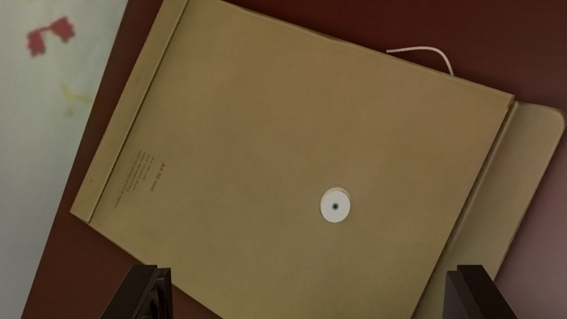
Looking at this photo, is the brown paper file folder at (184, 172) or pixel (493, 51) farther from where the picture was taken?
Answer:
The brown paper file folder at (184, 172)
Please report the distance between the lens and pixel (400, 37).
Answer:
Roughly 45.7 centimeters
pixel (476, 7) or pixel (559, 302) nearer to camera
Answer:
Pixel (559, 302)
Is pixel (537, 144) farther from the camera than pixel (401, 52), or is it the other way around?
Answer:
Pixel (401, 52)
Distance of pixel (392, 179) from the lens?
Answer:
Roughly 42.5 centimeters
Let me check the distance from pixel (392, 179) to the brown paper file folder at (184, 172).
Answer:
Roughly 18.8 centimeters
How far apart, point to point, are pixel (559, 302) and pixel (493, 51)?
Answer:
Roughly 17.5 centimeters
